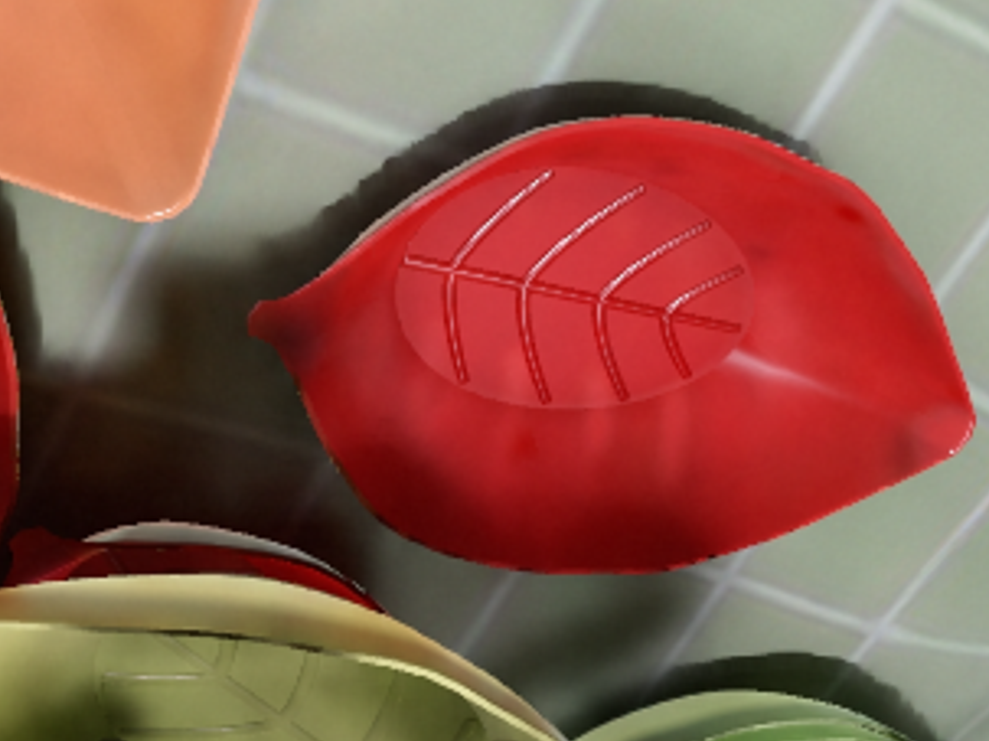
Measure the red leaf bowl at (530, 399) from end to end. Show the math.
Real size ≈ 8.4 cm
Edge pixels: (343, 479), (890, 224)
Apparent size = sqrt((890 - 343)^2 + (479 - 224)^2) = 604 px
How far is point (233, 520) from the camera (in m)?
0.23
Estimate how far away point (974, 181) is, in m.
0.23
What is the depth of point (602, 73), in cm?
20.8
